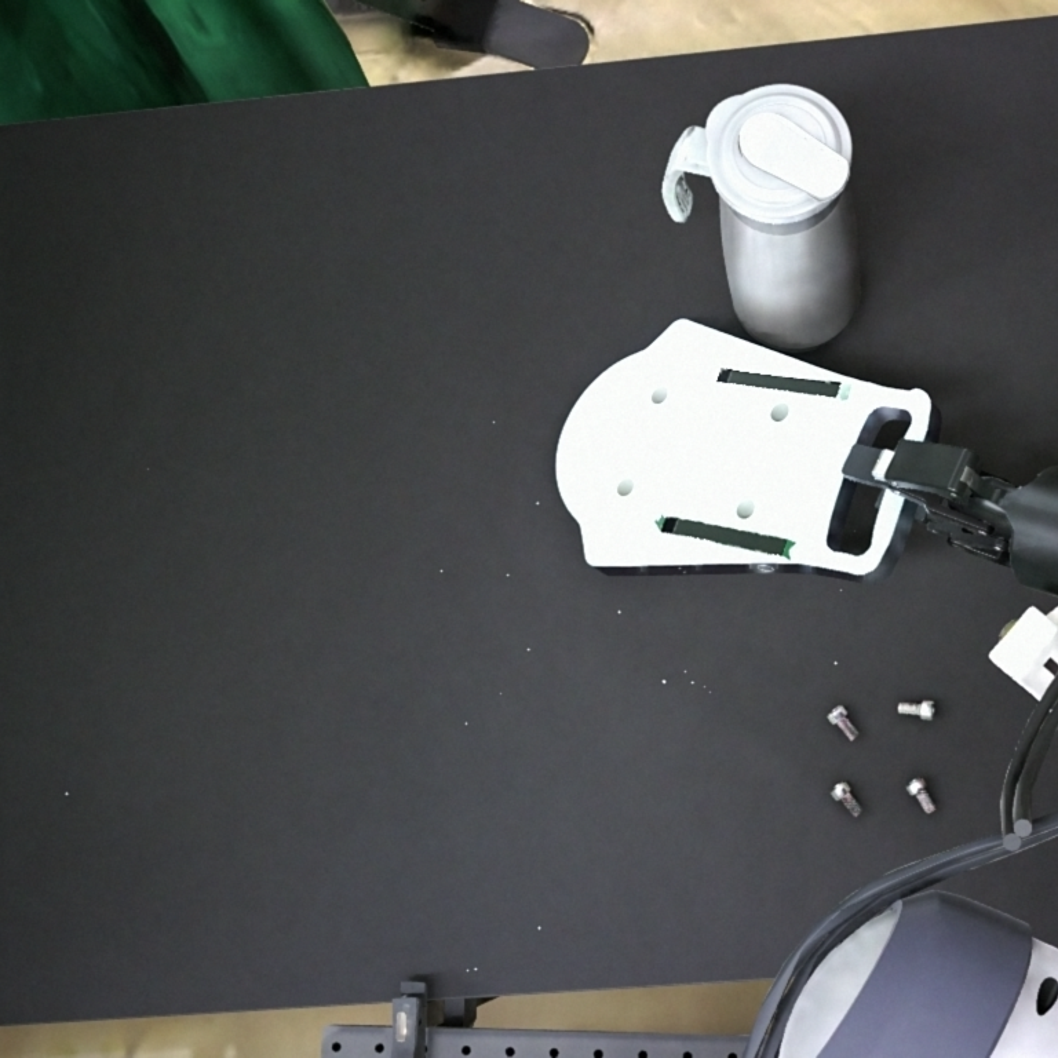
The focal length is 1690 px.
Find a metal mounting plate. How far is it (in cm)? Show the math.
Position in the image: (715, 404)
Endpoints: (709, 574), (775, 352)
Apparent size = √((775 - 709)² + (574 - 352)²) = 232 px
Real size ≈ 15.9 cm
Depth = focal length · real size / apparent size = 1690 · 15.9 / 232 = 115.8 cm
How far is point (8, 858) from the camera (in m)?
1.199
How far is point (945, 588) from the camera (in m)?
1.180
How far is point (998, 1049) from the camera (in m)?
0.472
